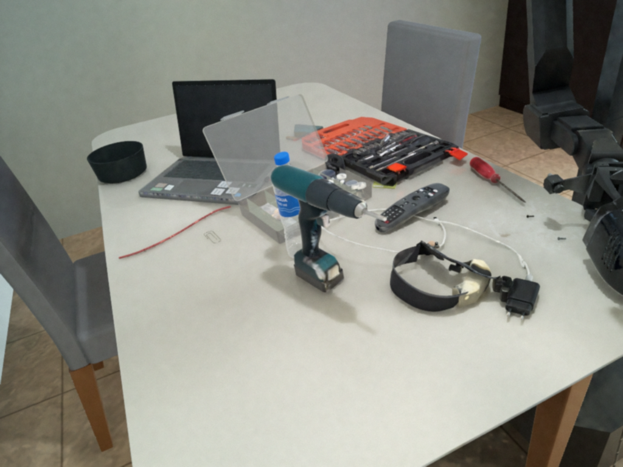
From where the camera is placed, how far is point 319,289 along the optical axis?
0.835 meters

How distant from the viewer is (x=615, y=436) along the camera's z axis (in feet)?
3.919

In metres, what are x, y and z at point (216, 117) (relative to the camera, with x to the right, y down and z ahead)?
(-0.265, -0.324, 1.312)

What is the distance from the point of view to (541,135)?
1085 millimetres

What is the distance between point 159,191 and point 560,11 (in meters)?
1.035

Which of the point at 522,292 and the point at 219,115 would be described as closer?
the point at 522,292

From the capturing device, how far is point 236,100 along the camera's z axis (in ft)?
4.173

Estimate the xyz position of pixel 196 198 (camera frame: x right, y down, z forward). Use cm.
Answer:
(-28.8, -8.7, 117.2)

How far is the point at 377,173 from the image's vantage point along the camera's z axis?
112.9 centimetres

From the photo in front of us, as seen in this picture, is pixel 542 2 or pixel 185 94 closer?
pixel 542 2

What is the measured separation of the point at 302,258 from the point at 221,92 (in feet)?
2.158

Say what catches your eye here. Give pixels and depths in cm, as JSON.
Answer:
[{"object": "black plug charger", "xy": [521, 291], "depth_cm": 74.7}, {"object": "white cable", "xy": [522, 265], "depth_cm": 82.8}, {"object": "socket tool case", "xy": [355, 137], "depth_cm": 134.4}, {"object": "clear parts organizer box", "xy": [252, 166], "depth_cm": 110.1}, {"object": "grey remote control", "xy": [405, 208], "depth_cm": 97.1}, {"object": "black bowl", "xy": [115, 156], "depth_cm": 141.4}]

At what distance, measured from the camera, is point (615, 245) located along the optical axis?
70.9 centimetres

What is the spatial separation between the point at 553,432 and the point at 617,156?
0.595 m

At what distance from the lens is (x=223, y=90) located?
1.275 metres

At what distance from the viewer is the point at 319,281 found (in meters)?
0.822

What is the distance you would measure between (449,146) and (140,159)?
33.56 inches
